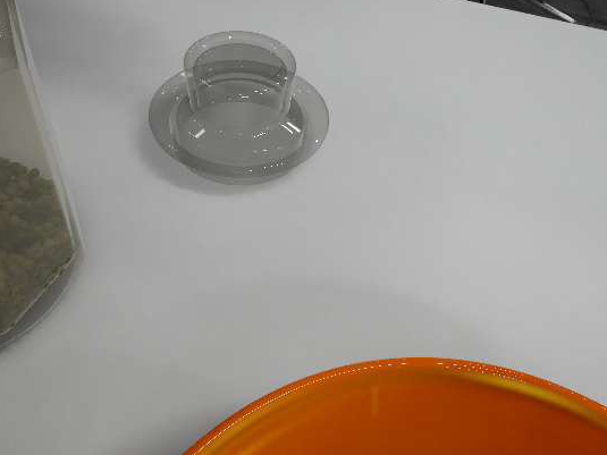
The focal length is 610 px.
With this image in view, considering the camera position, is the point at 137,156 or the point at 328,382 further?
the point at 137,156

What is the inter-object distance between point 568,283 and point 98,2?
36.9 cm

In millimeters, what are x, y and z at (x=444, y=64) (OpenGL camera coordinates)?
(100, 116, -432)

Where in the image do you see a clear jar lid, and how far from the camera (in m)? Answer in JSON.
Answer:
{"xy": [236, 81], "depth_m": 0.308}

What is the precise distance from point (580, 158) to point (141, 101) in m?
0.271

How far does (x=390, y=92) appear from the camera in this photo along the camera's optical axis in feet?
1.326

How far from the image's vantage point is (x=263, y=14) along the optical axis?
18.03 inches

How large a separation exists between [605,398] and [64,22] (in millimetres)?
402

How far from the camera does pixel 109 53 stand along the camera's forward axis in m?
0.408

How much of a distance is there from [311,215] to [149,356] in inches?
4.40

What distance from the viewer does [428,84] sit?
0.414 meters

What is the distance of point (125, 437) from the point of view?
9.38 inches

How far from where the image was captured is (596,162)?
1.220 ft

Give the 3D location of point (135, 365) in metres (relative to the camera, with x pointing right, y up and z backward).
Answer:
(-0.070, -0.058, -0.259)

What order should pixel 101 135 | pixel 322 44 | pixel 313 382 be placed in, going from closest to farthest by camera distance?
pixel 313 382
pixel 101 135
pixel 322 44

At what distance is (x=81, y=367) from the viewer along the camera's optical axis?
0.842 ft

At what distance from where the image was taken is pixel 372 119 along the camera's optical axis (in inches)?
15.08

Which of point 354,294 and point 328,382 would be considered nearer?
point 328,382
